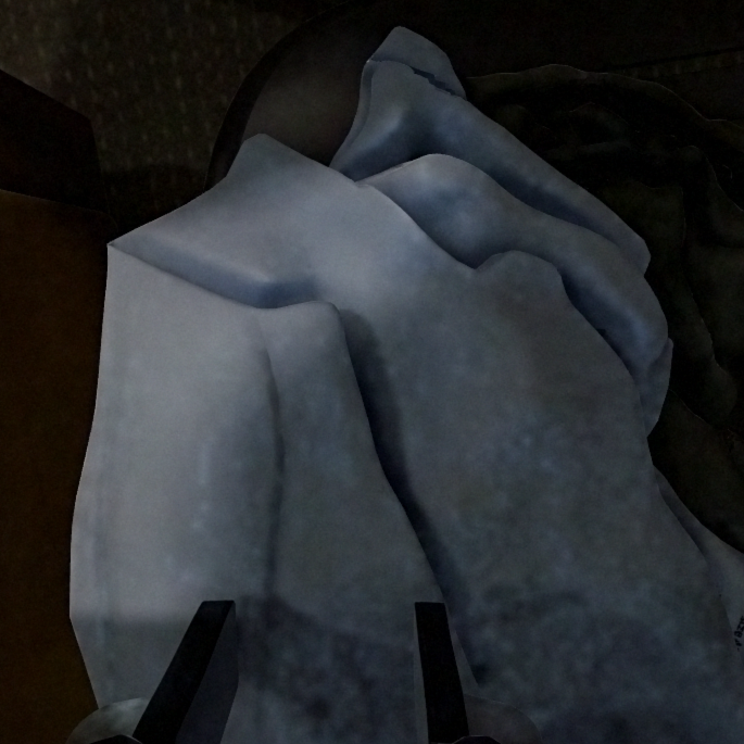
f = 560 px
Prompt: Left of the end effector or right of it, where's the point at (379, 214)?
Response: right

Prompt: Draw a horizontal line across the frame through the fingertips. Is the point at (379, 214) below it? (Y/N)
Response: N

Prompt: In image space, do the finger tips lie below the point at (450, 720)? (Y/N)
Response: N

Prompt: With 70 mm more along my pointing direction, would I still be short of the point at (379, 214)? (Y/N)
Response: N

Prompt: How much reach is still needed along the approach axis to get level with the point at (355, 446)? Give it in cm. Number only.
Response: 1.2

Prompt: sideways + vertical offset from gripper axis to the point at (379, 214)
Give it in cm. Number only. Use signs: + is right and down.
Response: (1.2, -9.5)

